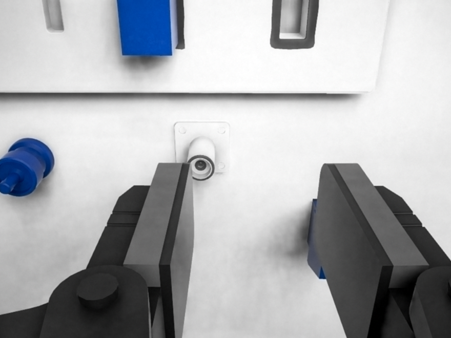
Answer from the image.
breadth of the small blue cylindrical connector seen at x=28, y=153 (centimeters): 1.3
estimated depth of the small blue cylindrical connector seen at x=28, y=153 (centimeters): 13.5
